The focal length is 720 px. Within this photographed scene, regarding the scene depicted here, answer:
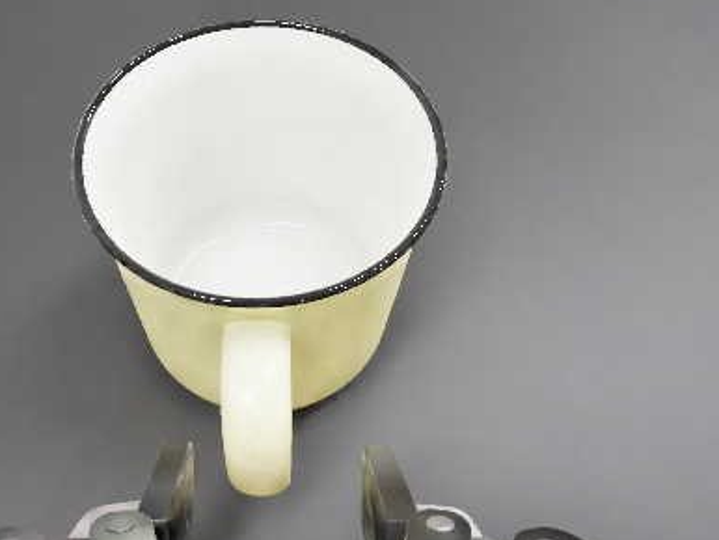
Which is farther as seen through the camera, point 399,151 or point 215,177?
point 215,177

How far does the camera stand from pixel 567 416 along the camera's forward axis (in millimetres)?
249

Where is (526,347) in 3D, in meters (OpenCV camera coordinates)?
(0.058, 0.028, 0.262)

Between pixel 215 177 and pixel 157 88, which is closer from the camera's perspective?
pixel 157 88

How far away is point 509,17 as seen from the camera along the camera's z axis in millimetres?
355

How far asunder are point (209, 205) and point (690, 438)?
181 millimetres

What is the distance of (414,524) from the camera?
0.128 meters

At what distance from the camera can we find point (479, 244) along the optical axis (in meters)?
0.284

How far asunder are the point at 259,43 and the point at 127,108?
0.044 meters

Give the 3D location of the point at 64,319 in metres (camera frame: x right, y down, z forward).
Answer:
(-0.106, 0.018, 0.249)

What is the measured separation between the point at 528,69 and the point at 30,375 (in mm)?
246

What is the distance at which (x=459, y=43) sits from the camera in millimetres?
343

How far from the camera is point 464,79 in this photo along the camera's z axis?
1.086ft

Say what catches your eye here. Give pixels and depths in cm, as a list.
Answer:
- yellow mug (233, 131): 23.8 cm

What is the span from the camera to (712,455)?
247 millimetres

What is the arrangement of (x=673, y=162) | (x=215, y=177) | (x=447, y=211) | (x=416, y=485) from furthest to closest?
(x=673, y=162) > (x=447, y=211) > (x=215, y=177) > (x=416, y=485)

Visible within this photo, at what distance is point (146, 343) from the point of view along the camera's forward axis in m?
0.247

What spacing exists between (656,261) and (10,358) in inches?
9.42
